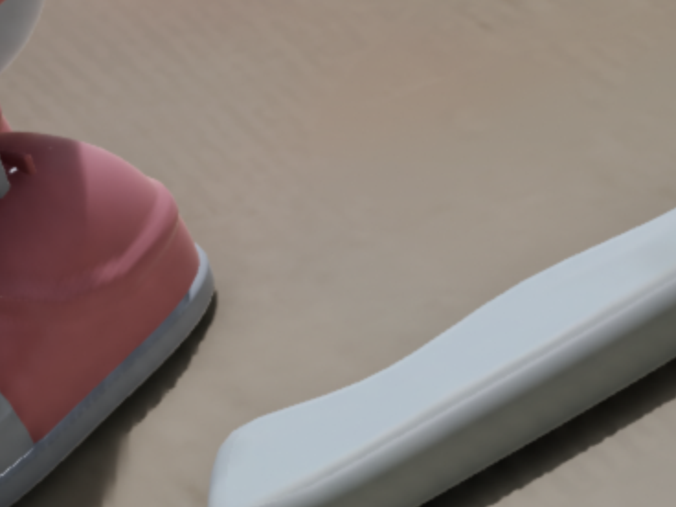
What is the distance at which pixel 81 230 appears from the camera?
0.558 meters

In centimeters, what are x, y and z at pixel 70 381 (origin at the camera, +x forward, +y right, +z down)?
(55.5, -3.9, 1.9)

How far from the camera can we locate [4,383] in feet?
1.791

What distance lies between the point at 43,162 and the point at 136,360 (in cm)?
3.3

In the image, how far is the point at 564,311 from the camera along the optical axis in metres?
0.532

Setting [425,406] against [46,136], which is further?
[46,136]

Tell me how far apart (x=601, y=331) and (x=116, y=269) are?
7.8cm

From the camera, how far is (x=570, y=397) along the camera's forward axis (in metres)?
0.525

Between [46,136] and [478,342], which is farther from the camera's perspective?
[46,136]

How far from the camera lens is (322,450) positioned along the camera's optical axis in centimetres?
51.9

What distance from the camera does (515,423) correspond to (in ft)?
1.710

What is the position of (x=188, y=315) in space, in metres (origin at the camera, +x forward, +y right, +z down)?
(0.573, -0.023, 0.009)

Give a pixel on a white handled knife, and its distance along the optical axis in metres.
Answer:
(471, 386), 0.522 metres

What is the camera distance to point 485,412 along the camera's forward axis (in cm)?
51.9

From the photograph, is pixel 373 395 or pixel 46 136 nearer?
pixel 373 395

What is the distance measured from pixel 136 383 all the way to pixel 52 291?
2.2cm

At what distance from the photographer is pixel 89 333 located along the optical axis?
1.829ft

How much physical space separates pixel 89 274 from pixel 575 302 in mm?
74
